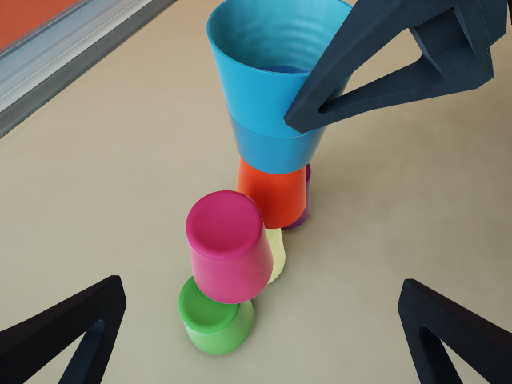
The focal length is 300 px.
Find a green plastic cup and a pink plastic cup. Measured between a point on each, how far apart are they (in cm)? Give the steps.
Green plastic cup: at (203, 317), depth ≈ 26.2 cm
Pink plastic cup: at (211, 232), depth ≈ 21.2 cm
Gap across the image ≈ 8.1 cm
Depth gap = 26.2 - 21.2 = 5.0 cm
Straight-line distance = sqrt(gap across the image^2 + depth gap^2) = sqrt(8.1^2 + 5.0^2) = 9.5 cm
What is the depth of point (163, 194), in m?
0.431
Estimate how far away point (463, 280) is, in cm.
36.1
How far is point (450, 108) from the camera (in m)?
0.514
